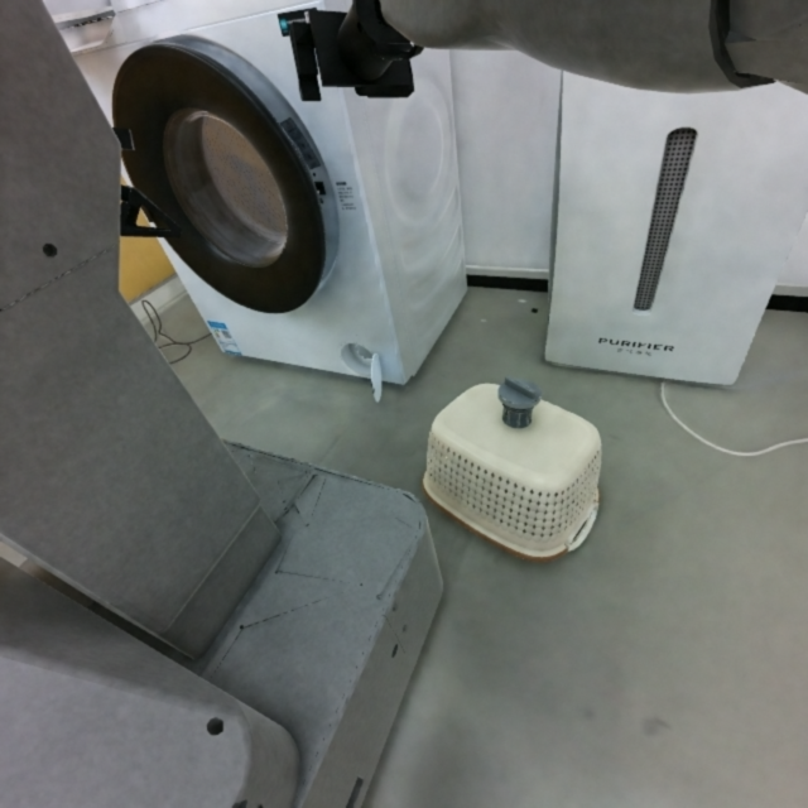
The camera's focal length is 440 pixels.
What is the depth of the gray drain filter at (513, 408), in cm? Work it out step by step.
True size ≈ 7.8 cm
Edges: (506, 425), (525, 380)
Apparent size = √((525 − 506)² + (425 − 380)²) = 49 px
Distance from the camera = focal length × true size ÷ apparent size = 440 × 7.8 ÷ 49 = 70.0 cm
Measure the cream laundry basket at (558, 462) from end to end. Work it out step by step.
True size ≈ 30.9 cm
Edges: (429, 431), (598, 509)
Apparent size = √((598 − 429)² + (509 − 431)²) = 186 px
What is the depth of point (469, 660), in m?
0.633
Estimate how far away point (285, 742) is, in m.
0.373
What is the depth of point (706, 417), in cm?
86.8
